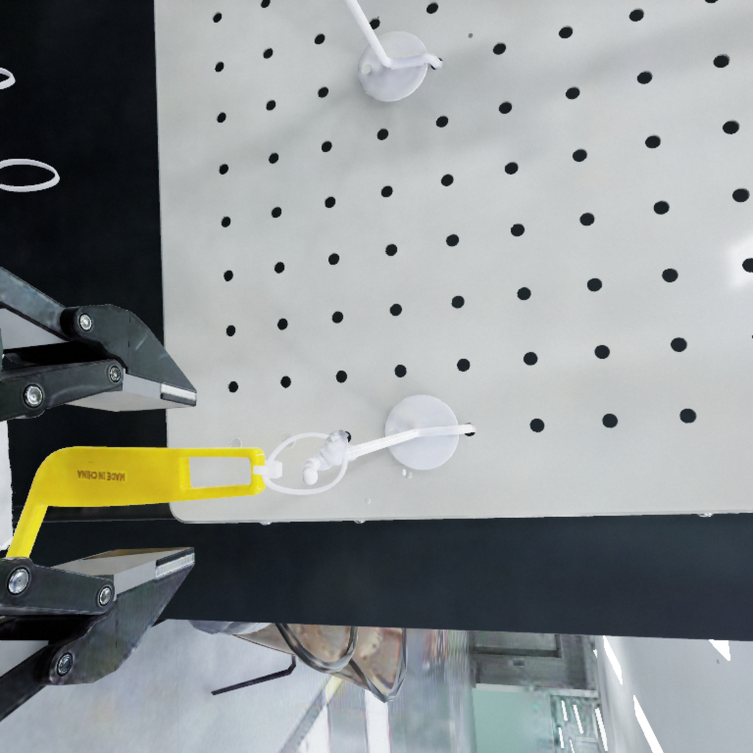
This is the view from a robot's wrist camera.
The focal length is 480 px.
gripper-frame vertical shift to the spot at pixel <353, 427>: up by 2cm
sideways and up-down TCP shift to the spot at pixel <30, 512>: left by 6cm / down by 1cm
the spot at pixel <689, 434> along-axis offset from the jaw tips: 6cm
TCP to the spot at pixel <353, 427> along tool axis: 7cm
